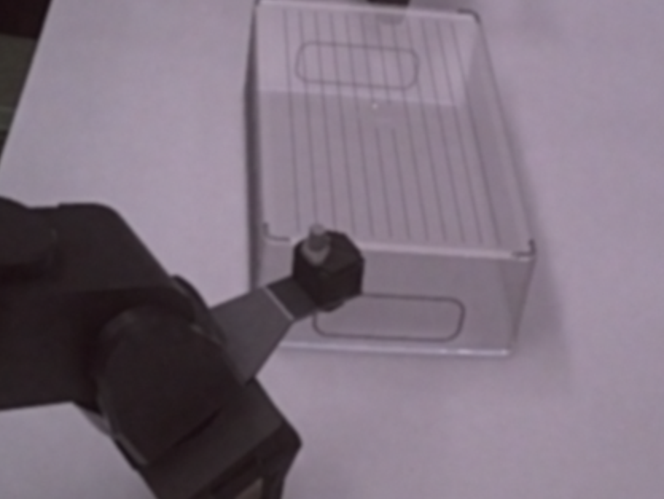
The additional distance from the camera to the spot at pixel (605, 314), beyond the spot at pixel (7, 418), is 12.3 centimeters.
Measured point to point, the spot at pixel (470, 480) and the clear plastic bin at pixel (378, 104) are 24.6 centimeters apart.
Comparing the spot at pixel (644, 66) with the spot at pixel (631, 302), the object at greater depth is the spot at pixel (644, 66).
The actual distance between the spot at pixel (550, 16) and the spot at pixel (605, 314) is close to 34.2 centimeters.
